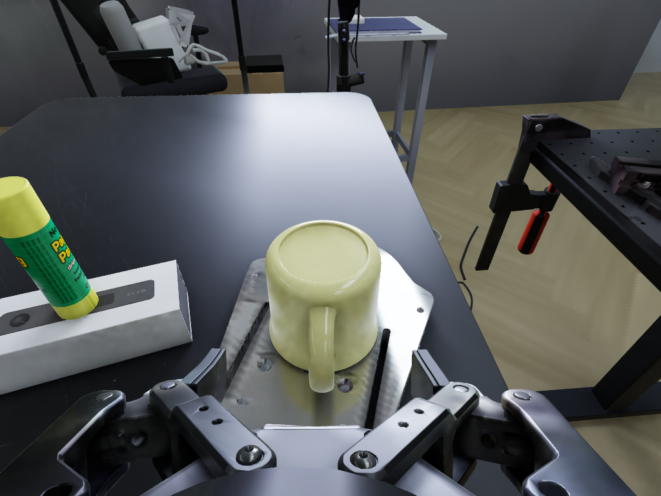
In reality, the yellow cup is 3.1in wide.
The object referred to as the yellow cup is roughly 5.1in long.
